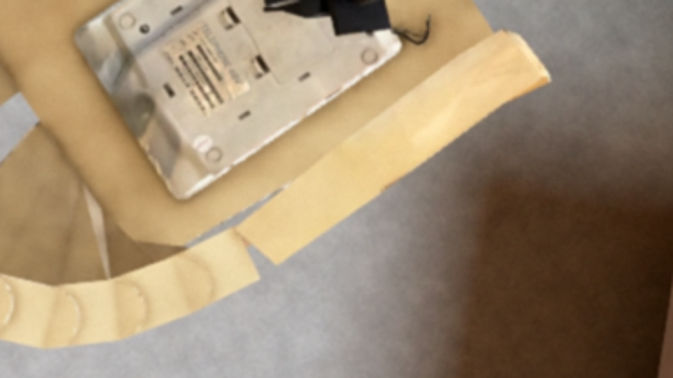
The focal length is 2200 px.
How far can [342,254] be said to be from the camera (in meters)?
2.343

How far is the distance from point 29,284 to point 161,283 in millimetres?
113

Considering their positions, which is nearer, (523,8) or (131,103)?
(131,103)

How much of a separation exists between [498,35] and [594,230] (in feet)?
2.245

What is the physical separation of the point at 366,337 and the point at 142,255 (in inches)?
24.30

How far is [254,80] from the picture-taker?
1.890 meters

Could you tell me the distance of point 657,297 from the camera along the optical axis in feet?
7.720

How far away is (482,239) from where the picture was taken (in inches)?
92.45

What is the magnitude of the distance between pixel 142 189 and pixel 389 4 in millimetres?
271

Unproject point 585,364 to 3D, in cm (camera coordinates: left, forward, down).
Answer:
(-26.3, 234.9, 18.6)

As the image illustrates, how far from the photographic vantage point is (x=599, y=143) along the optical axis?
235.4cm

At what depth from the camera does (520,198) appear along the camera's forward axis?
2.350 meters

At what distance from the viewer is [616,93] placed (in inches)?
92.75

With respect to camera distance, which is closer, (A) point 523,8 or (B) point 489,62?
(B) point 489,62

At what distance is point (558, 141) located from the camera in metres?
2.353

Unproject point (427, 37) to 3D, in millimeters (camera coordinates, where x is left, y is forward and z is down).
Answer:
(-80, 1920, -133)

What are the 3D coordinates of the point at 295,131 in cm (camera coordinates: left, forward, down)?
(3.6, 192.6, -5.1)

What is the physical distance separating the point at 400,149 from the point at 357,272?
2.164 ft

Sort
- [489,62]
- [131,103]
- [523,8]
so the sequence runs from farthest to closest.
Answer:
[523,8]
[131,103]
[489,62]

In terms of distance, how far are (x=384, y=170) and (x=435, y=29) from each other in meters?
0.273

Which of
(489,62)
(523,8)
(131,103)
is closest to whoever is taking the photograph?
(489,62)

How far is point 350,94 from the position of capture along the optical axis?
192.8 centimetres
